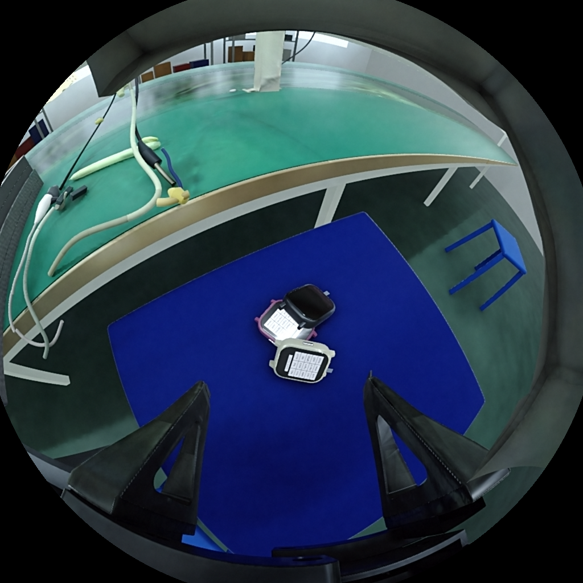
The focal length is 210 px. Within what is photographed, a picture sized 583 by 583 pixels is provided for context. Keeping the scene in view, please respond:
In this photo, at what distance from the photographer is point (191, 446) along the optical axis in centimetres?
7.0

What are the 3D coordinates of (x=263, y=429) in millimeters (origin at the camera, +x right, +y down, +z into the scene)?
(-27, 130, 171)

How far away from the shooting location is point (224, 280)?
22.8cm

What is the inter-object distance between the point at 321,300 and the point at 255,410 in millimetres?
125

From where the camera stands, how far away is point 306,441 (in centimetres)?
17.0

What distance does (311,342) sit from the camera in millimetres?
181

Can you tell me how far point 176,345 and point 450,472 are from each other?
0.23 meters

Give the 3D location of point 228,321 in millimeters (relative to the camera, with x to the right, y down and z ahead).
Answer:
(-65, 31, 210)

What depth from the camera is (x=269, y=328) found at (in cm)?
19.7

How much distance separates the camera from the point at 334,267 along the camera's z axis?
0.25m

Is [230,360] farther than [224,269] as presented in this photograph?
No

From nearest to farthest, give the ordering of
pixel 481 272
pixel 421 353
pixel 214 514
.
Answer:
pixel 214 514, pixel 421 353, pixel 481 272

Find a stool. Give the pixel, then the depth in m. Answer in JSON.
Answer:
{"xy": [503, 239], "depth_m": 0.734}

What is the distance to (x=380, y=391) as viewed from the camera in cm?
7.9

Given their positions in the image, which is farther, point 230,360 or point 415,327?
point 415,327

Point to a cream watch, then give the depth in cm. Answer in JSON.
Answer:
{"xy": [299, 366], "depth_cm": 17.9}

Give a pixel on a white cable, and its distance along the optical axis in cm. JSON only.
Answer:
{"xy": [56, 261], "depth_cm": 9.6}

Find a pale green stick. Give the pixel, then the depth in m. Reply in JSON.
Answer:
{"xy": [123, 156], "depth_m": 0.162}

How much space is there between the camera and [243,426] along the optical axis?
0.17 m

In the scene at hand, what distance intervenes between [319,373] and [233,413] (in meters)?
0.09

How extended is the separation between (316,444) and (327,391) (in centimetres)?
5.7
